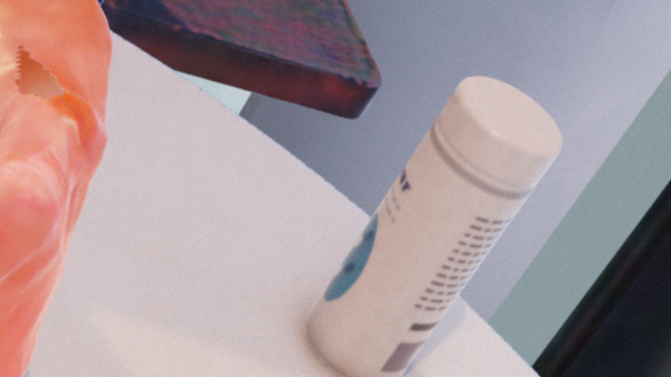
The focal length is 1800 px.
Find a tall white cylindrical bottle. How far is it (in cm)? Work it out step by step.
Pixel: (401, 301)
Endpoints: (364, 228), (460, 293)
Span in pixels = √((460 - 364)² + (293 - 228)²) = 116 px
True span ≈ 4.1 cm
Depth = focal length · true span / span in pixels = 1800 · 4.1 / 116 = 63.6 cm
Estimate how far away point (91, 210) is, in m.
0.66
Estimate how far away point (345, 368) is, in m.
0.65
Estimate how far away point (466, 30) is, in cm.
244.8
